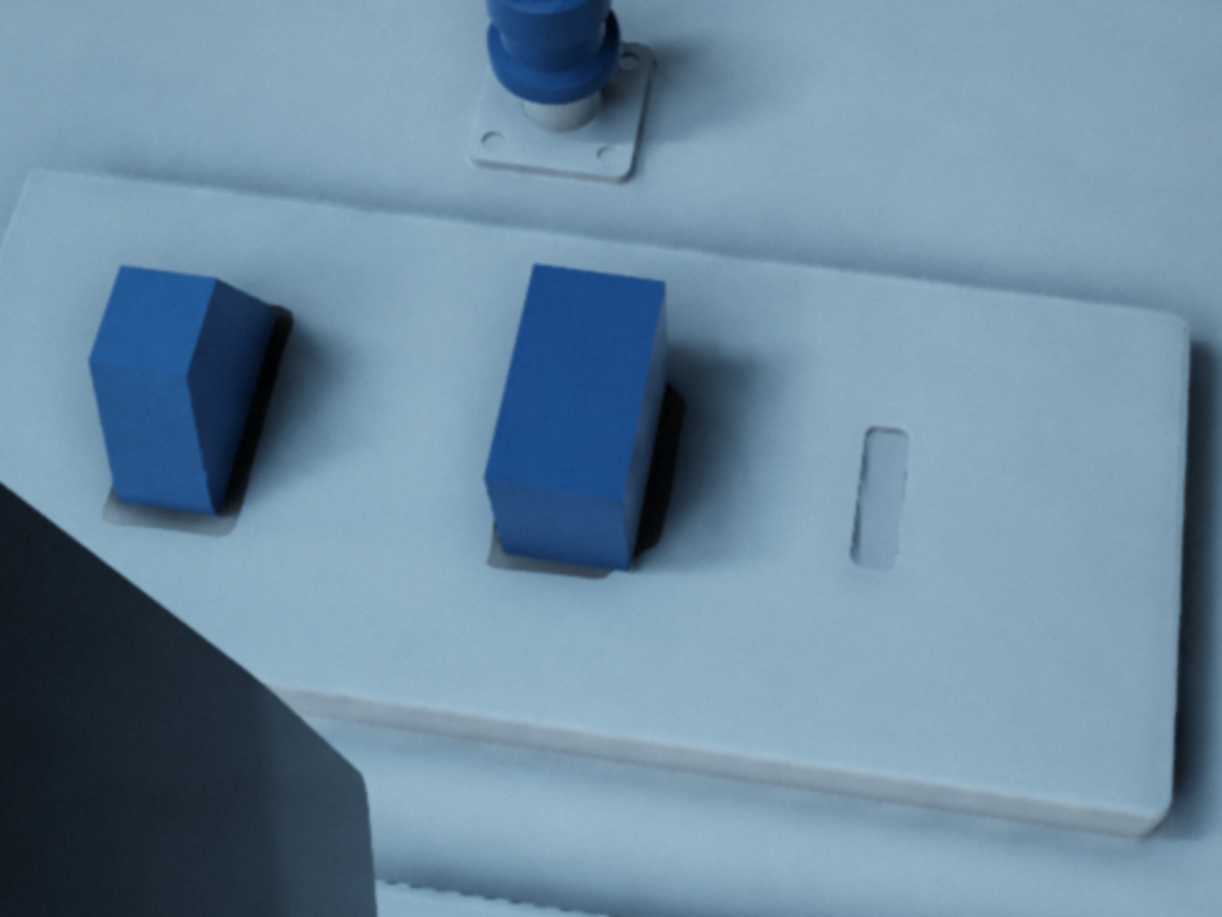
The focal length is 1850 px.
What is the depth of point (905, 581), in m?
0.167
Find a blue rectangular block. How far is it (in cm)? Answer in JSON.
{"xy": [553, 403], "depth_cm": 15.6}
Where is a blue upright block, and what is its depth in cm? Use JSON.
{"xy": [205, 353], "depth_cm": 16.1}
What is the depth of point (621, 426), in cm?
15.5
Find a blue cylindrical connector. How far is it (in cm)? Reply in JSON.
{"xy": [553, 29], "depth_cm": 17.8}
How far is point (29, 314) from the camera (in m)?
0.179
